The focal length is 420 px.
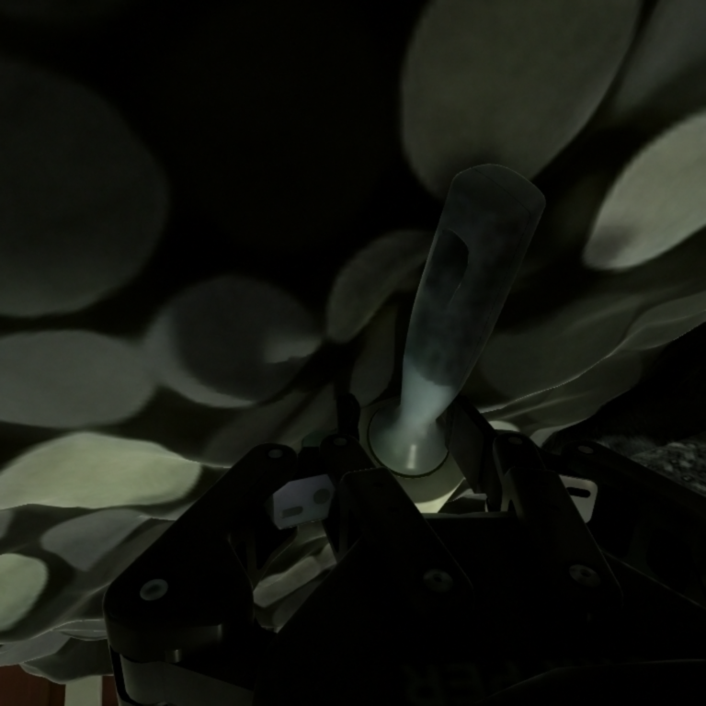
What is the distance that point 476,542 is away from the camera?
3.40 inches

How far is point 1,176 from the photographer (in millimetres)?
73

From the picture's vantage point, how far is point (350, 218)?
0.365ft

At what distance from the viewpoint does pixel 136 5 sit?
0.211 feet

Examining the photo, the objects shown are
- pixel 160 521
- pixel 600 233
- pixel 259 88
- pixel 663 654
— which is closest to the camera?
pixel 663 654

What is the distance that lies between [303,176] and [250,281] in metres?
0.030

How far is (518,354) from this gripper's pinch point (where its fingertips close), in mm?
64

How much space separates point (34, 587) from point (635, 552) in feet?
1.029

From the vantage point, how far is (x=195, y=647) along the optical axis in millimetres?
67

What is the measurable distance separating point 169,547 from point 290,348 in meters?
0.062

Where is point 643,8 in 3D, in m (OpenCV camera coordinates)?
(0.061, -0.072, 0.087)

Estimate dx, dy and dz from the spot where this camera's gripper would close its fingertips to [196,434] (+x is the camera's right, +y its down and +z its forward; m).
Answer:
(-0.076, 0.004, -0.019)

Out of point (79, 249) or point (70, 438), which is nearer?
point (79, 249)

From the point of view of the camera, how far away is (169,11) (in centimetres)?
6.6

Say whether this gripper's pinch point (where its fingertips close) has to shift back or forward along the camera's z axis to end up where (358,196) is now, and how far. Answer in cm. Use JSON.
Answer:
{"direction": "back", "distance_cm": 6.1}

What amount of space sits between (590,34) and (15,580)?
35.5cm

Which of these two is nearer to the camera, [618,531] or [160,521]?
[618,531]

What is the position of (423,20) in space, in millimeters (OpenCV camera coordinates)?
(15, -70, 88)

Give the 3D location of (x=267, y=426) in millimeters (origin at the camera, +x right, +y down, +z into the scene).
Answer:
(-33, 29, 163)

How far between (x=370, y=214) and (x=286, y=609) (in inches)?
18.58

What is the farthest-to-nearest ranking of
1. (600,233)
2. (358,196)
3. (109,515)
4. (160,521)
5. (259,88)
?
1. (160,521)
2. (109,515)
3. (600,233)
4. (358,196)
5. (259,88)

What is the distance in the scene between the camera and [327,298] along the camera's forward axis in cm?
12.1

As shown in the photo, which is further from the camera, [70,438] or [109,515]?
[109,515]

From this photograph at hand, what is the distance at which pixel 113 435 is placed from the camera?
0.147 m

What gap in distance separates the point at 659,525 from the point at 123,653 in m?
0.116

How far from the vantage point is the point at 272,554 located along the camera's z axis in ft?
0.360

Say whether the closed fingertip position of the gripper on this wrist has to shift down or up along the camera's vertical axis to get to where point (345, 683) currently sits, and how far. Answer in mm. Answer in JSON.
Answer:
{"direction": "down", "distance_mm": 21}
